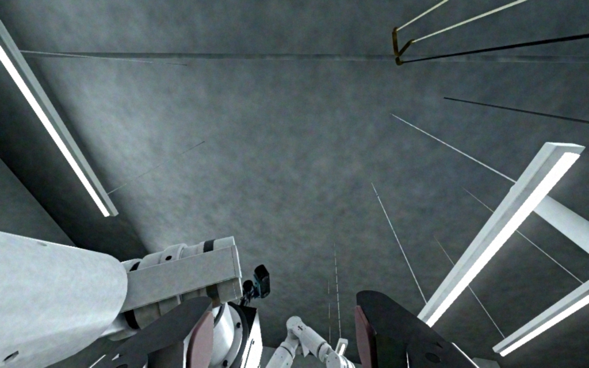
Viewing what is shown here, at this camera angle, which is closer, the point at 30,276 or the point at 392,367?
the point at 392,367

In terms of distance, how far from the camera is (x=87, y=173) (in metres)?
1.25

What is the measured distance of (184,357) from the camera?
8.7 cm

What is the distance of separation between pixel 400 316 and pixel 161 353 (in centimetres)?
11.9

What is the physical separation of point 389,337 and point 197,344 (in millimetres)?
96

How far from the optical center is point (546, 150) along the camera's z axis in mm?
590

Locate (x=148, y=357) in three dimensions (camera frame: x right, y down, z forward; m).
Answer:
(-0.064, 0.076, 0.079)

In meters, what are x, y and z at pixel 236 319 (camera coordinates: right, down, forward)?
(-0.143, 0.332, 0.446)

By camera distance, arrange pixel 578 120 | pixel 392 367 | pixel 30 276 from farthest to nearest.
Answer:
pixel 578 120 → pixel 30 276 → pixel 392 367

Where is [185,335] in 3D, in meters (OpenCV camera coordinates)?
(-0.054, 0.075, 0.090)

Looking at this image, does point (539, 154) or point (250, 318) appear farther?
point (539, 154)

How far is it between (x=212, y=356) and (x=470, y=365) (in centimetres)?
44.6

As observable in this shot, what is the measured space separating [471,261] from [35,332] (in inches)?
49.52

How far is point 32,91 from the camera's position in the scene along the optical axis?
0.99m

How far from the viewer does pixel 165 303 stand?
24.1 centimetres

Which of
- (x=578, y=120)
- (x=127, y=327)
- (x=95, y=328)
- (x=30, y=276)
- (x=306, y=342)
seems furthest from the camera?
(x=578, y=120)

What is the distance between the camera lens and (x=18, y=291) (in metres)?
0.10

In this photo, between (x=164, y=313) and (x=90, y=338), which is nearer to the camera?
(x=90, y=338)

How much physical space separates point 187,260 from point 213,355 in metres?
0.24

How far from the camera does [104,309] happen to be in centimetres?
16.5

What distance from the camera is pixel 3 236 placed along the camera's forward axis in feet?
0.36

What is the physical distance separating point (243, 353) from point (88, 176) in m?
1.62

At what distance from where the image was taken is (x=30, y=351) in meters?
0.11
